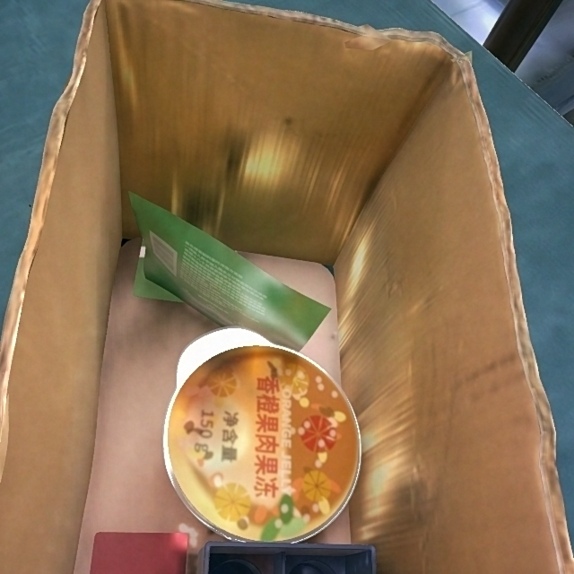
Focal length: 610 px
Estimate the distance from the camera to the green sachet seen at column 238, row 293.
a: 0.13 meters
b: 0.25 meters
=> b
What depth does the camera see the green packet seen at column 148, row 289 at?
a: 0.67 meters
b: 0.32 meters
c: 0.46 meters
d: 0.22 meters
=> b
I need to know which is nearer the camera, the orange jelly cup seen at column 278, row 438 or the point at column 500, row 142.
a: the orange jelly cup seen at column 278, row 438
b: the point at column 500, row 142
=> a
